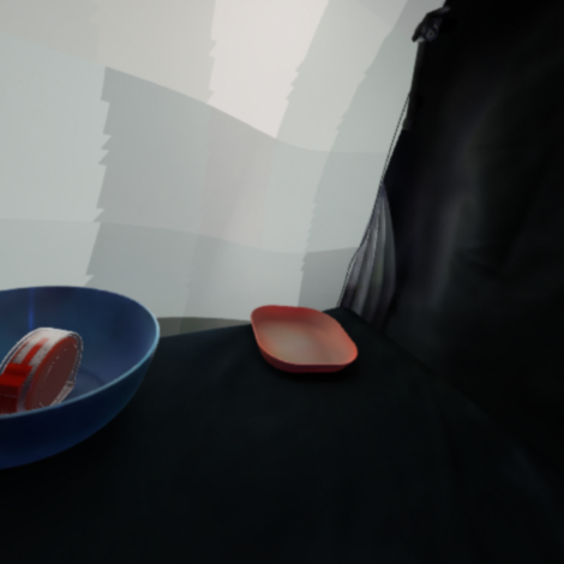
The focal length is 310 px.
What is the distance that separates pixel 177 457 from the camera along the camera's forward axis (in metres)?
0.26

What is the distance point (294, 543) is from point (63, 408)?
164 millimetres

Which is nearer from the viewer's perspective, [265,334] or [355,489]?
[355,489]

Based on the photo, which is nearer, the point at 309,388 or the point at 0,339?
the point at 0,339

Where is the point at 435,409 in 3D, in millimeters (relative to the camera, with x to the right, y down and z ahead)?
(181, 146, 360)

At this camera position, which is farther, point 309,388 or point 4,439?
point 309,388

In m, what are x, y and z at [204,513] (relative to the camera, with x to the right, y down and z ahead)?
(-0.046, 0.149, 0.227)

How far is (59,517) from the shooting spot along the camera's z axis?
0.693ft

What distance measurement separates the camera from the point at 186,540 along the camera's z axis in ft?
0.69

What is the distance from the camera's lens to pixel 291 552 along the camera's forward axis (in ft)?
0.71

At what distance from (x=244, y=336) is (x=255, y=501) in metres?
0.20

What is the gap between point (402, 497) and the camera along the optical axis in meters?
0.26

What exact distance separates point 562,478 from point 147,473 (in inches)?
15.17

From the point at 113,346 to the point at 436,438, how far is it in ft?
1.08

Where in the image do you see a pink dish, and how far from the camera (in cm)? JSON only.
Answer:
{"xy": [293, 349], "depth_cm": 40.9}

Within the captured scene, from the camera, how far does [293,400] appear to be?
0.33 metres

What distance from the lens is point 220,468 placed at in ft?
0.84

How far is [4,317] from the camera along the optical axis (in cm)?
27.8
